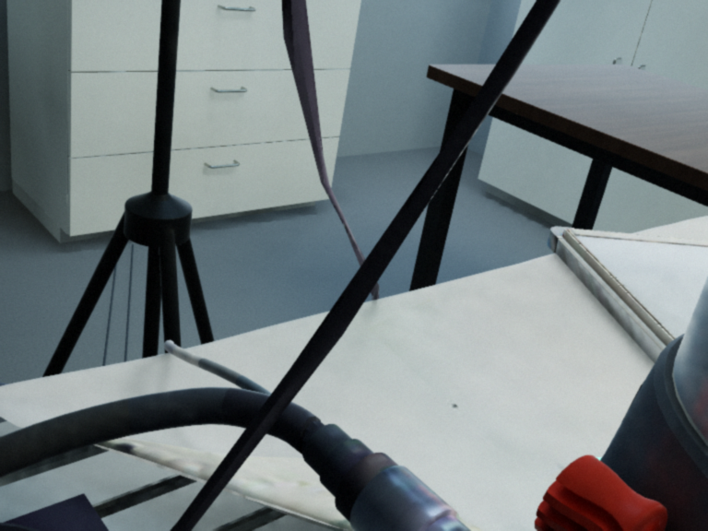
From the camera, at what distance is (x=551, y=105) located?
4.629ft

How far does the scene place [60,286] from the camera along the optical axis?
1.980 meters

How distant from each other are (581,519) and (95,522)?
0.256 metres

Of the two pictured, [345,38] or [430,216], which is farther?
[345,38]

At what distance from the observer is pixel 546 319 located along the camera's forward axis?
59.1 cm

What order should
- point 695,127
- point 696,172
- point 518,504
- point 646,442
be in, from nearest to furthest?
1. point 646,442
2. point 518,504
3. point 696,172
4. point 695,127

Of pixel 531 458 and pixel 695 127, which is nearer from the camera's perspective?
pixel 531 458

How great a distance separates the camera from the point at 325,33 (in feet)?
7.768

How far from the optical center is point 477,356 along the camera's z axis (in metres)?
0.526

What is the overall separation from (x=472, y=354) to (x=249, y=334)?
149 millimetres

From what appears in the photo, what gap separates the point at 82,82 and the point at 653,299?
1684mm

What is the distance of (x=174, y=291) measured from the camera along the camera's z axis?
0.941 m

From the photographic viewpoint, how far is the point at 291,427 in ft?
0.974

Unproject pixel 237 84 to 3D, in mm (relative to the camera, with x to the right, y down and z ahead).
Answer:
(-333, -518, 2246)

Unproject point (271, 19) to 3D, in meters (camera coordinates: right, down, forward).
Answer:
(-0.234, -0.696, 2.225)

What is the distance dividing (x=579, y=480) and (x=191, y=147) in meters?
2.179

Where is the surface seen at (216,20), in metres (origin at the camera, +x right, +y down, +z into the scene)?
(-0.371, -0.659, 2.116)

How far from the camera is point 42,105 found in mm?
2106

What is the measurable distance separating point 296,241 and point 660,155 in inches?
55.13

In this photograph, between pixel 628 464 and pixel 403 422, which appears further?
pixel 403 422

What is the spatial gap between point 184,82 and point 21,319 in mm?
764

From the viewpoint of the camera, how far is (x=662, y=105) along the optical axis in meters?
1.584

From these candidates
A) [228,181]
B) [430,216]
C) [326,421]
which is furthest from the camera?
[228,181]
